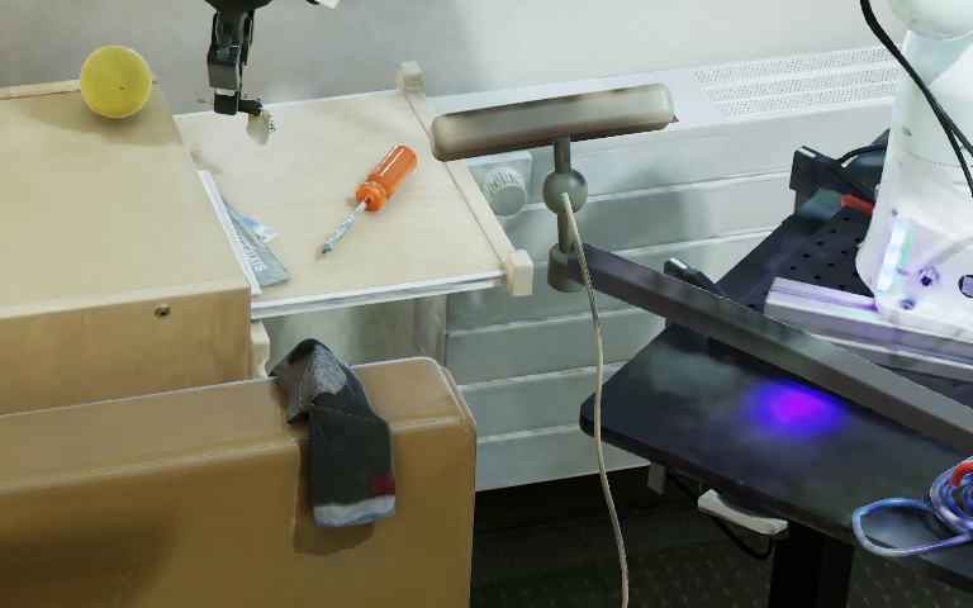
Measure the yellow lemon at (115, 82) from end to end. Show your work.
Physical span ≈ 6.9 cm
Edge pixels: (115, 45), (115, 117)
Span in the image = 117 - 45 = 72 px
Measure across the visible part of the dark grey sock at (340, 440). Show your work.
Physical span ≈ 16.8 cm
Edge pixels: (310, 338), (366, 523)
Span in the image = sqrt((366 - 310)^2 + (523 - 338)^2) = 193 px
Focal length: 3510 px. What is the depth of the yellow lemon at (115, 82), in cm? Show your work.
Depth = focal length * physical span / span in the image = 3510 * 6.9 / 72 = 336.4 cm
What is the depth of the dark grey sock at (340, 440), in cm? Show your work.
Depth = focal length * physical span / span in the image = 3510 * 16.8 / 193 = 305.5 cm
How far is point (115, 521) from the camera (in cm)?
300.3
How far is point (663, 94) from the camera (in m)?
2.49
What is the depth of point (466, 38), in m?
3.66
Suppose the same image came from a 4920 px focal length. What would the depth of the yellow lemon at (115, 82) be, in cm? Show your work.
Depth = focal length * physical span / span in the image = 4920 * 6.9 / 72 = 471.5 cm
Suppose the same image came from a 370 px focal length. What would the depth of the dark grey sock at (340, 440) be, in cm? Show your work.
Depth = focal length * physical span / span in the image = 370 * 16.8 / 193 = 32.2 cm
